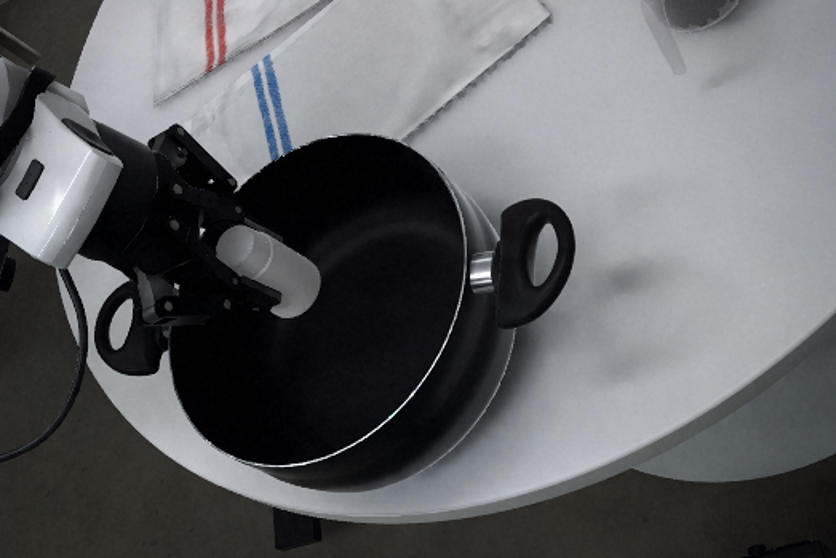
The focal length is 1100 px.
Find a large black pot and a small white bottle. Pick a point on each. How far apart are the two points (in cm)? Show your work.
Large black pot: at (432, 323), depth ≈ 80.2 cm
Small white bottle: at (288, 274), depth ≈ 71.2 cm
Gap in the image plane ≈ 10.5 cm
Depth gap = 80.2 − 71.2 = 9.0 cm
Total distance = √(gap in the image plane² + depth gap²) = √(10.5² + 9.0²) = 13.8 cm
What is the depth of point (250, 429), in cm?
82.2
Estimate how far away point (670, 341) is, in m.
0.703
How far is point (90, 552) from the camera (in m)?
1.862
